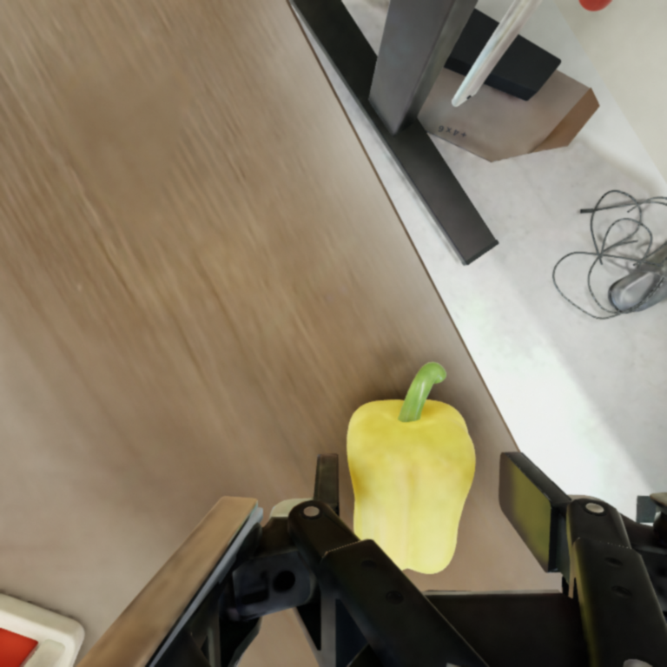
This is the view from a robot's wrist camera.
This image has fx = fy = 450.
Operator: How far into the scene is the mouse @ <641, 287>, counting from the camera?
Robot: 862 mm
Operator: How far is the point at <148, 570> from me, looking through this camera?
Robot: 193 mm
Operator: Which is the closer of the two, the yellow bell pepper @ <396, 448> or the point at <281, 450>?
Robot: the yellow bell pepper @ <396, 448>
Operator: Which is further into the scene, the point at <98, 221> or the point at <300, 544>?
Robot: the point at <98, 221>
